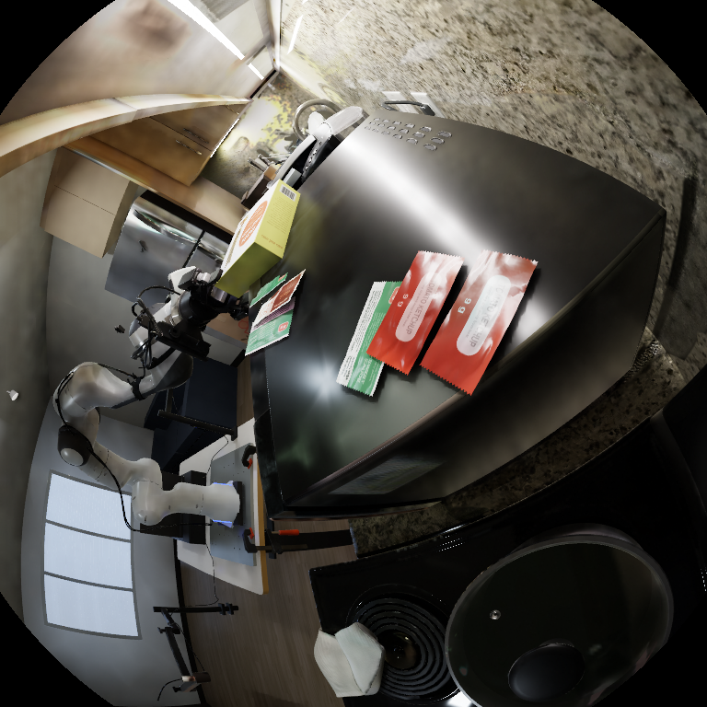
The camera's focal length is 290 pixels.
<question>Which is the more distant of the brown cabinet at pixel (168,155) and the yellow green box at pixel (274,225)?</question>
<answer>the brown cabinet</answer>
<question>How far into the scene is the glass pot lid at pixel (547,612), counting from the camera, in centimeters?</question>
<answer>roughly 12.1 centimetres</answer>
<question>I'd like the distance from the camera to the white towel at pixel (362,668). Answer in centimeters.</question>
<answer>roughly 24.5 centimetres</answer>
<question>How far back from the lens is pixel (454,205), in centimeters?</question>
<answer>roughly 18.0 centimetres</answer>
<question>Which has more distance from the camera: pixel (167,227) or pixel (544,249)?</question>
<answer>pixel (167,227)</answer>
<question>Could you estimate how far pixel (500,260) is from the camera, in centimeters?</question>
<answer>roughly 13.8 centimetres</answer>
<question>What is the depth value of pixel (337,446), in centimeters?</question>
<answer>roughly 18.2 centimetres</answer>
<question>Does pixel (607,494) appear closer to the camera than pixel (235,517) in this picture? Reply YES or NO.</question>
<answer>YES</answer>
